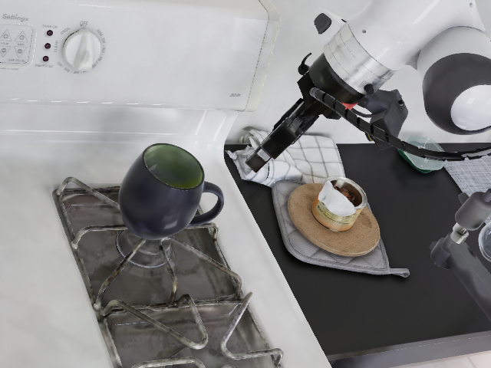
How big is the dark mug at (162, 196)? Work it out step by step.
Physical size ≈ 12.8 cm
Opposite edges: (125, 226), (201, 166)
Apparent size = √((201 - 125)² + (226 - 166)²) = 97 px
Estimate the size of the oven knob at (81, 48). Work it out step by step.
Physical size ≈ 5.0 cm
Opposite edges: (71, 65), (91, 33)
Apparent size = √((91 - 71)² + (65 - 33)²) = 38 px
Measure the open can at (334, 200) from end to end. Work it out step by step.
Physical size ≈ 8.4 cm
Opposite edges: (318, 191), (358, 215)
Apparent size = √((358 - 318)² + (215 - 191)²) = 47 px
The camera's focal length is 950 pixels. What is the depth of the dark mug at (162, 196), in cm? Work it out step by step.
Distance = focal length × physical size / apparent size = 950 × 12.8 / 97 = 125.4 cm
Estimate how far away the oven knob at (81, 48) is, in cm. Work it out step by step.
Distance = focal length × physical size / apparent size = 950 × 5.0 / 38 = 125.0 cm
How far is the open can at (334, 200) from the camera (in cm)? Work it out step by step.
Distance = focal length × physical size / apparent size = 950 × 8.4 / 47 = 169.8 cm
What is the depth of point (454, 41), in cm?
111.2
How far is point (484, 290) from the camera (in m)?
1.038
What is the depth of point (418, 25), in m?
1.103
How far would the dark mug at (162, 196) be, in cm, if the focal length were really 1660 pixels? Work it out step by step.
Distance = focal length × physical size / apparent size = 1660 × 12.8 / 97 = 219.1 cm
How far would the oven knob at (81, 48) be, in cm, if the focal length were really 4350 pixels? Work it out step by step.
Distance = focal length × physical size / apparent size = 4350 × 5.0 / 38 = 572.4 cm
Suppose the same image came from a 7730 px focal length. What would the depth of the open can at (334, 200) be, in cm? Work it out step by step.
Distance = focal length × physical size / apparent size = 7730 × 8.4 / 47 = 1381.5 cm
